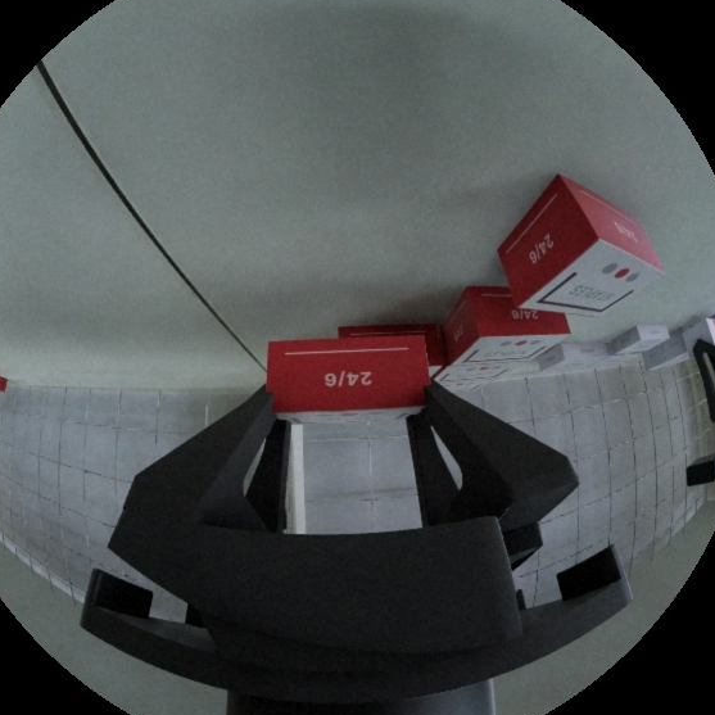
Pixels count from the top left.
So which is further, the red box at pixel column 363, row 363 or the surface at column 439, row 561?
It would be the red box at pixel column 363, row 363.

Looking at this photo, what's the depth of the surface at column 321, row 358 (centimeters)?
It's about 9.2 cm away.

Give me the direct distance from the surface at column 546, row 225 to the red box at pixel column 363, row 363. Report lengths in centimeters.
It comes to 7.2 cm.

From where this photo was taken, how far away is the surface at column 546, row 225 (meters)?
The camera is 0.065 m from the surface at column 546, row 225.

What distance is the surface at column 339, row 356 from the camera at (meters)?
Around 0.092 m.

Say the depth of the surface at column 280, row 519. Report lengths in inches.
3.4 in or so.

